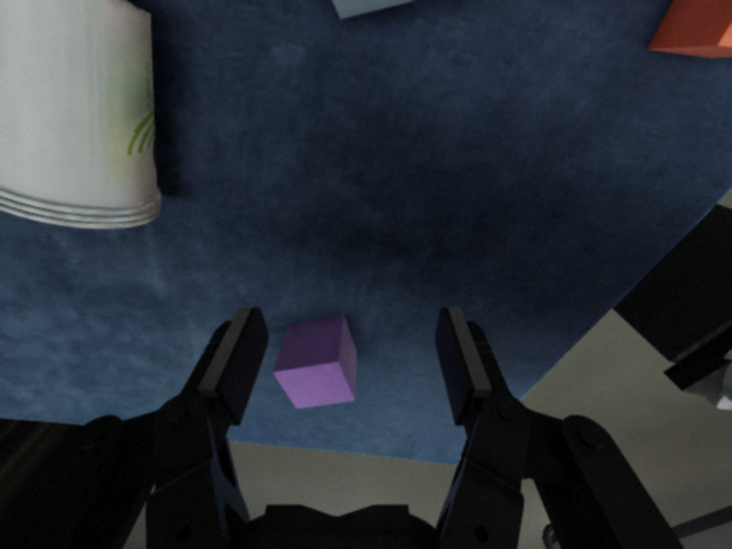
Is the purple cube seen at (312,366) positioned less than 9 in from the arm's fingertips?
yes
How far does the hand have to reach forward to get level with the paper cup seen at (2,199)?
1.1 in.
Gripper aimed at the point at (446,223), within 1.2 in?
no
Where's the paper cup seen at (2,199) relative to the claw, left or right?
Left, no doubt.
